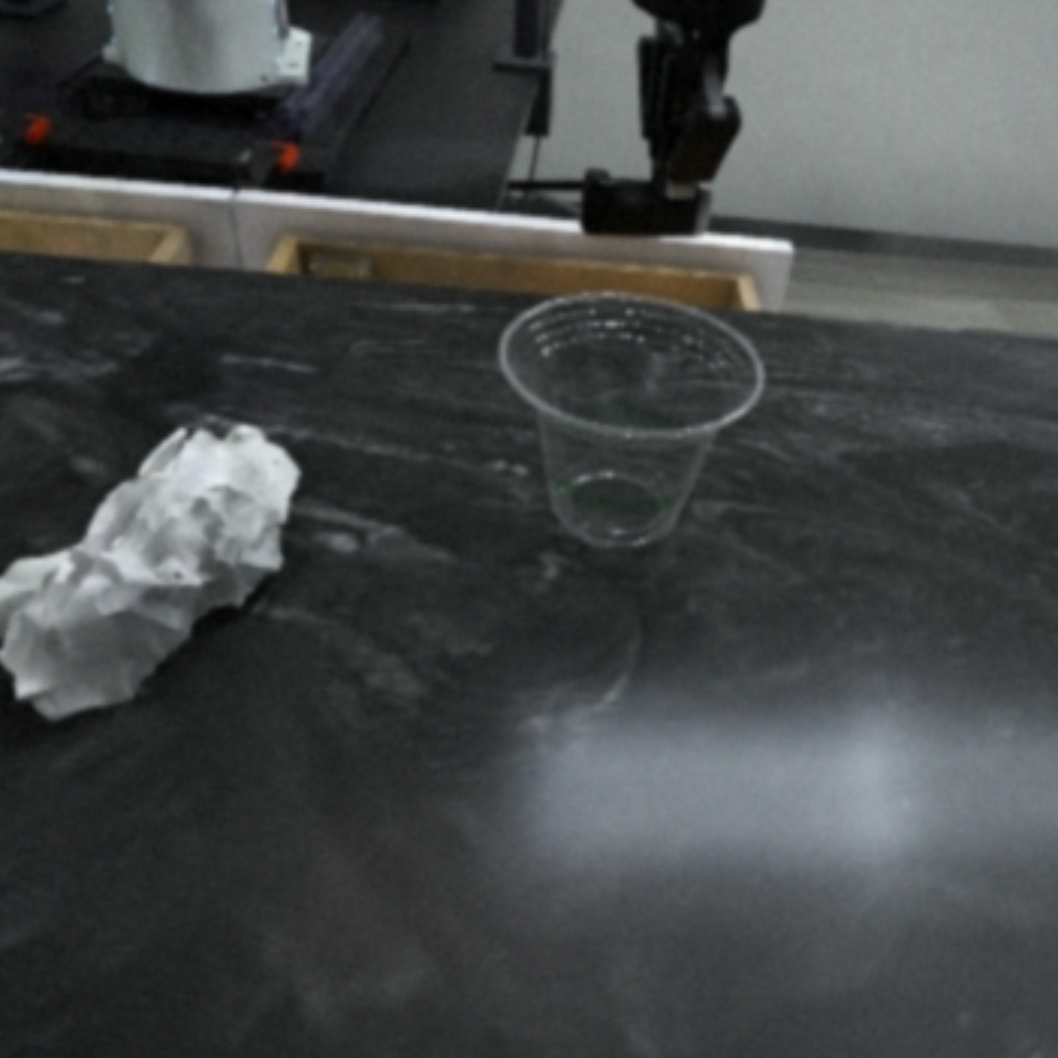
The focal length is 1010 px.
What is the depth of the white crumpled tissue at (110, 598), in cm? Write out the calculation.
True size ≈ 11.6 cm
Edges: (14, 674), (288, 458)
Size in pixels = √((288 - 14)² + (674 - 458)²) = 349 px
Depth = focal length · true size / size in pixels = 1010 · 11.6 / 349 = 33.6 cm
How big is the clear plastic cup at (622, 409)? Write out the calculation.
True size ≈ 9.0 cm
Edges: (504, 331), (702, 463)
Size in pixels = √((702 - 504)² + (463 - 331)²) = 238 px
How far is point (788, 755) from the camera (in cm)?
34.8
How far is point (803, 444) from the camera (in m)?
0.488
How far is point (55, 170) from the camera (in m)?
0.867
